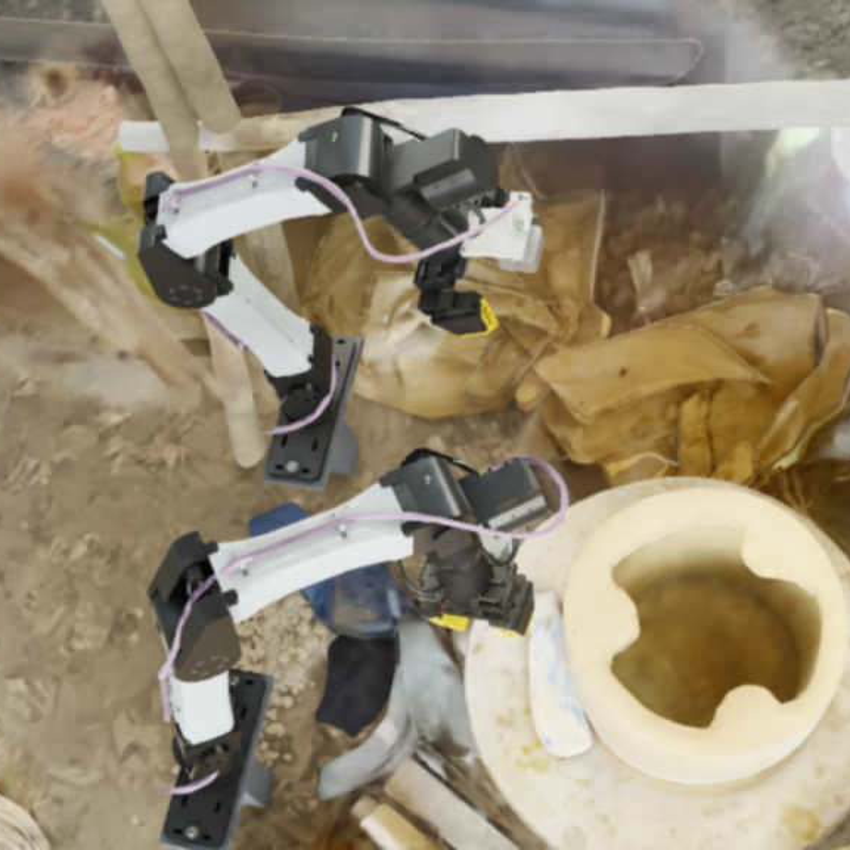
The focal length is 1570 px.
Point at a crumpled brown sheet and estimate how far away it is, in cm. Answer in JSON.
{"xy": [716, 362], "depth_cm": 201.2}
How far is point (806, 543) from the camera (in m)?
1.561
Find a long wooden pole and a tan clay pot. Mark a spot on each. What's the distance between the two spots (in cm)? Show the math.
Long wooden pole: at (161, 70), depth ≈ 173.3 cm
Tan clay pot: at (738, 629), depth ≈ 171.1 cm
Difference in the image plane ≈ 88.5 cm
Depth difference = 173.3 − 171.1 = 2.2 cm
Distance = √(difference in the image plane² + depth difference²) = √(88.5² + 2.2²) = 88.5 cm
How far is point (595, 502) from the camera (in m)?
1.821
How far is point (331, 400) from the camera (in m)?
1.935
